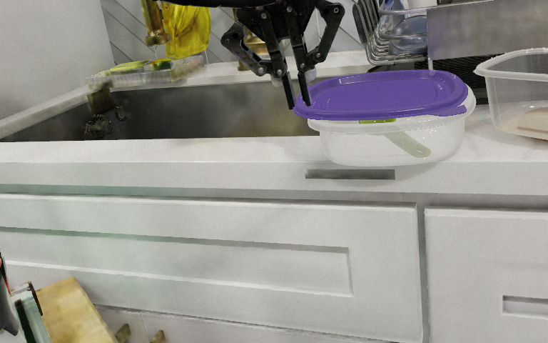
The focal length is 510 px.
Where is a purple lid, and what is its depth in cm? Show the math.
Location: (350, 102)
Endpoints: (296, 99), (468, 91)
Apparent size = sqrt((468 - 296)**2 + (99 - 91)**2) = 172 px
Actual size ~ 17.3 cm
Depth = focal length * actual size / apparent size = 510 * 17.3 / 172 = 51.3 cm
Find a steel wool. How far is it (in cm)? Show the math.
Location: (101, 123)
Endpoints: (97, 115), (97, 139)
Apparent size = 139 - 115 = 24 px
Actual size ~ 5.4 cm
Depth = focal length * actual size / apparent size = 510 * 5.4 / 24 = 114.8 cm
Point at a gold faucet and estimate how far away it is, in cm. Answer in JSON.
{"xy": [156, 34], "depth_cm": 97.4}
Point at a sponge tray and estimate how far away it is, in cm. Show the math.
Location: (183, 69)
Endpoints: (87, 83), (204, 66)
Apparent size = sqrt((204 - 87)**2 + (83 - 66)**2) = 118 px
Actual size ~ 27.4 cm
Depth = focal length * actual size / apparent size = 510 * 27.4 / 118 = 118.4 cm
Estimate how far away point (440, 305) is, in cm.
57.6
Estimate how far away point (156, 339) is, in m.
0.759
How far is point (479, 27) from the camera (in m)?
0.601
